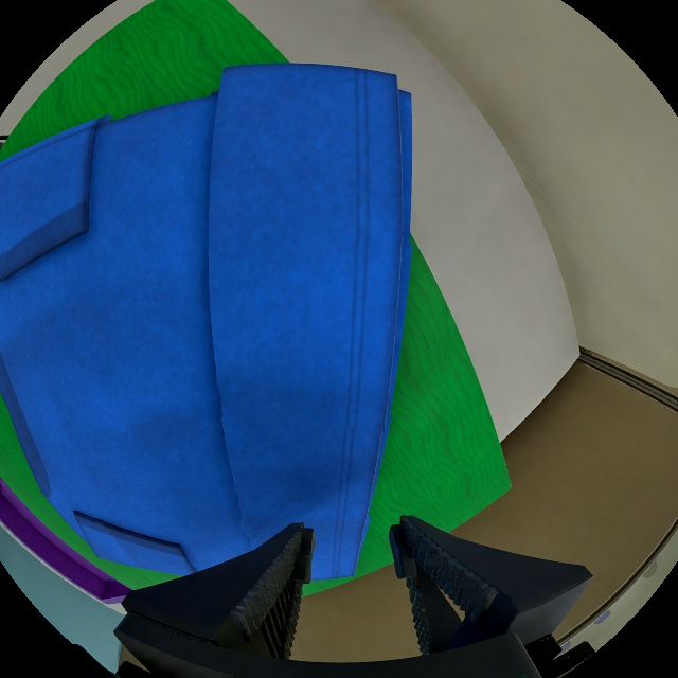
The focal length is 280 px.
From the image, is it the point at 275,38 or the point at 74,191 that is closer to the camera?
the point at 74,191

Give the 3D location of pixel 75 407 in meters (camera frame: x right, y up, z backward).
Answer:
(-0.146, -0.038, -0.103)

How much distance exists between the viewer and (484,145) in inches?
7.84

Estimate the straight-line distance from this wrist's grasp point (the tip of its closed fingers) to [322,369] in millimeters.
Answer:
71

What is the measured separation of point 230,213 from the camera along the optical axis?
0.087 meters

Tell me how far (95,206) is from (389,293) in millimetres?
137

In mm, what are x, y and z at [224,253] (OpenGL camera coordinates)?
(-41, 31, -92)

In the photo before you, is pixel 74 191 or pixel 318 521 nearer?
pixel 74 191

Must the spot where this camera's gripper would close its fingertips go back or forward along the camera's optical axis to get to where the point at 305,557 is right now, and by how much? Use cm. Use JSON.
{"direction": "back", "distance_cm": 2.0}

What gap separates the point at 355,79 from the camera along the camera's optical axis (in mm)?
79

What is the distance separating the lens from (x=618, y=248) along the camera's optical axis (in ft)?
0.528

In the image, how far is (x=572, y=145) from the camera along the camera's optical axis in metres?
0.137

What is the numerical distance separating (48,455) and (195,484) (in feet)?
0.408

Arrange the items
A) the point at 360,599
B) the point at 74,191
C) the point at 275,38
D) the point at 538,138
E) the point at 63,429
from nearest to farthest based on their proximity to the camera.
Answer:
the point at 74,191 < the point at 63,429 < the point at 275,38 < the point at 538,138 < the point at 360,599

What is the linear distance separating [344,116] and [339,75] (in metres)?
0.021

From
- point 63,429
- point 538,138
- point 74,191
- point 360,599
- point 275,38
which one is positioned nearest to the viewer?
point 74,191

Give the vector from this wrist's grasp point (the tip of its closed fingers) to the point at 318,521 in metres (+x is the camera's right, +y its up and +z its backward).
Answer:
(-0.018, -0.026, -0.043)

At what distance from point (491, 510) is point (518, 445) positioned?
0.098 meters

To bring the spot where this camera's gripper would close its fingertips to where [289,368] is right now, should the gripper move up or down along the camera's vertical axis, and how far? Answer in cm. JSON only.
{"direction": "up", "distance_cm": 6.9}

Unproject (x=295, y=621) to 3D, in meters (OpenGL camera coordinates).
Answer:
(-0.015, -0.098, -0.060)

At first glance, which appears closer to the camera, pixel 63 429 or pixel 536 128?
pixel 63 429

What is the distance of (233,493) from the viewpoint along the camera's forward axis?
0.133 metres

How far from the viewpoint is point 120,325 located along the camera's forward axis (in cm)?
9.8

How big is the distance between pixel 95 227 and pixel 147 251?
0.033 m

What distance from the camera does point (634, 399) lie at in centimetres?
20.8

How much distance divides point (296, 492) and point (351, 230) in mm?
126

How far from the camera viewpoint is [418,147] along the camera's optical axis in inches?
7.60
